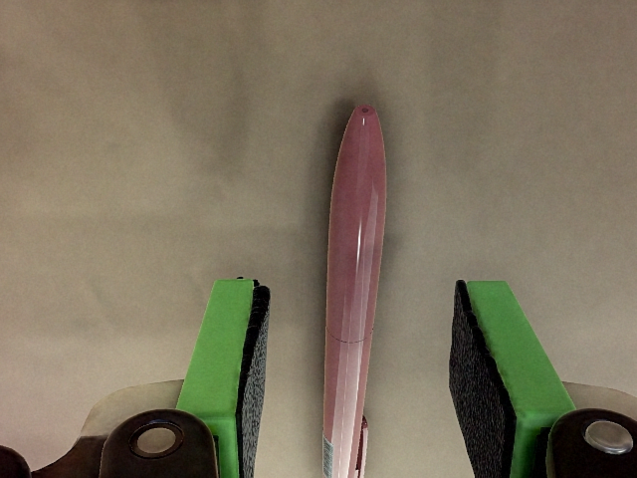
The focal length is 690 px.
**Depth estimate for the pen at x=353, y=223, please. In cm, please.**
About 11.9 cm.

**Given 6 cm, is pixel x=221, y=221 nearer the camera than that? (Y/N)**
N

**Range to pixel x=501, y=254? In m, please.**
I'd estimate 0.140 m.

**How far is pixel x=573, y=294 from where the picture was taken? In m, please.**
I'd estimate 0.149 m.

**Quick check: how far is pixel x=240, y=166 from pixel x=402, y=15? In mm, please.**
39 mm or so.

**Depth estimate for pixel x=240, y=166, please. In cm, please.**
About 12.4 cm.

